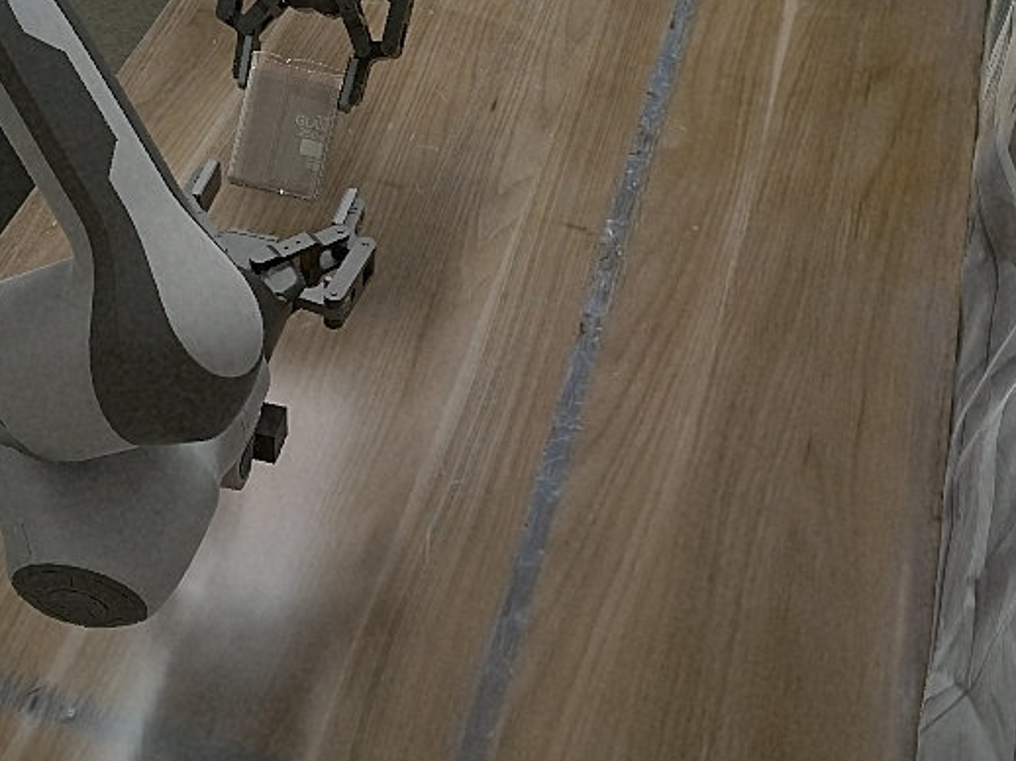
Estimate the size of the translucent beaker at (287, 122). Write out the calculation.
Real size ≈ 9.6 cm
Endpoints: (273, 194), (300, 58)
Size in the image = sqrt((300 - 273)^2 + (194 - 58)^2) = 139 px
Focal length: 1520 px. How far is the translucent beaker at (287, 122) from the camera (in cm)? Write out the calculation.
Distance from the camera = focal length * real size / size in the image = 1520 * 9.6 / 139 = 105.0 cm
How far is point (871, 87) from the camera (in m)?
1.378
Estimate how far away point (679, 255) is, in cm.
122.4
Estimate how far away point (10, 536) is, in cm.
73.8
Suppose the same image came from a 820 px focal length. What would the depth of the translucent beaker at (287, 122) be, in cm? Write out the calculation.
Distance from the camera = focal length * real size / size in the image = 820 * 9.6 / 139 = 56.6 cm
